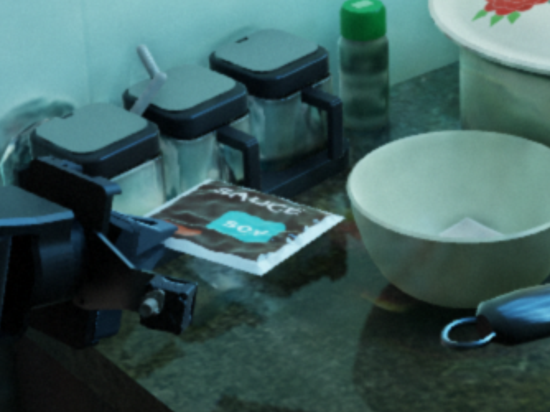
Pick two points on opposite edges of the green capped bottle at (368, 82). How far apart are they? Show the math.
True size ≈ 4.0 cm
Opposite edges: (339, 84), (388, 82)
Size in pixels = √((388 - 339)² + (84 - 82)²) = 49 px
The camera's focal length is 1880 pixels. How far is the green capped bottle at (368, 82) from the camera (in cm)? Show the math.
Distance from the camera = focal length × true size / size in pixels = 1880 × 4.0 / 49 = 153.5 cm
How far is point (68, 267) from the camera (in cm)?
107.6
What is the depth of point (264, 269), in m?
1.15
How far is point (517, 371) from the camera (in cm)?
121.2
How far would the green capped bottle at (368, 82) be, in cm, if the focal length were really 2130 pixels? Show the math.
Distance from the camera = focal length × true size / size in pixels = 2130 × 4.0 / 49 = 173.9 cm
